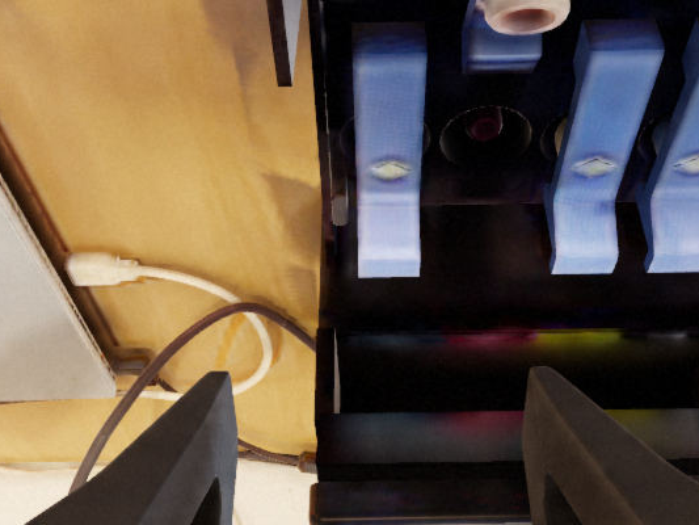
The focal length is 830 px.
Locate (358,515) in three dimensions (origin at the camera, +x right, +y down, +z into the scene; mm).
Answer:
(1, 40, 131)

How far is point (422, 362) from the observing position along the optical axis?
17.0 cm

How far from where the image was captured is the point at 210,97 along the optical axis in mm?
297

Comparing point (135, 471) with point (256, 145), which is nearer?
point (135, 471)

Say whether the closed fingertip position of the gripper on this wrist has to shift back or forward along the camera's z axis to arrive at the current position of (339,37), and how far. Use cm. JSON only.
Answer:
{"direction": "forward", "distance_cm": 2.3}

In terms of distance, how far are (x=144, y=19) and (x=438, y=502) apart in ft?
0.65

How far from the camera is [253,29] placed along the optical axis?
273 millimetres

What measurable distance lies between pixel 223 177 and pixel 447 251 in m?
0.18

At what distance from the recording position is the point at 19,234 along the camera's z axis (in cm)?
32.7

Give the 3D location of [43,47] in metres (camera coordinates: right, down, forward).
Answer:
(-0.102, -0.072, 0.280)

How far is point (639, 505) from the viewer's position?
74 mm

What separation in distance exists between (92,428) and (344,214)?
40.4cm

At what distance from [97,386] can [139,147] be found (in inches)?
6.24

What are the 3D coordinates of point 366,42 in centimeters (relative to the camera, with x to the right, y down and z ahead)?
(0.3, -3.4, 12.6)

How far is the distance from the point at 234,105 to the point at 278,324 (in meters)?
0.13

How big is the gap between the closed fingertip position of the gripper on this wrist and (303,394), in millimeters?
364

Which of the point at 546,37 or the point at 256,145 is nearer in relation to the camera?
the point at 546,37

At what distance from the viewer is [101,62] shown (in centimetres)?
28.5

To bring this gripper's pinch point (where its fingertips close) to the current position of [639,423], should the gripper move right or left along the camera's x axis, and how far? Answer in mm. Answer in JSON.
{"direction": "right", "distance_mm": 46}

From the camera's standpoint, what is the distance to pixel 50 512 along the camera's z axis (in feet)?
0.25

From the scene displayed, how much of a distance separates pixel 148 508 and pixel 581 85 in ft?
0.30

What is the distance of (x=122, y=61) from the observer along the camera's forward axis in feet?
0.93

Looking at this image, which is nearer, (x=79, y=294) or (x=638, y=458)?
(x=638, y=458)

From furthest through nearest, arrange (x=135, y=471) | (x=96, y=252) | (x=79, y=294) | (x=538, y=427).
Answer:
(x=79, y=294)
(x=96, y=252)
(x=538, y=427)
(x=135, y=471)

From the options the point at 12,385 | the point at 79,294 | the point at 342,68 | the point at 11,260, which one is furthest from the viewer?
the point at 12,385

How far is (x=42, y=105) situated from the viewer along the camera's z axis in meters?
0.30

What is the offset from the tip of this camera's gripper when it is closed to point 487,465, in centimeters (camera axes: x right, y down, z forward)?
(1.9, 1.4, 2.0)
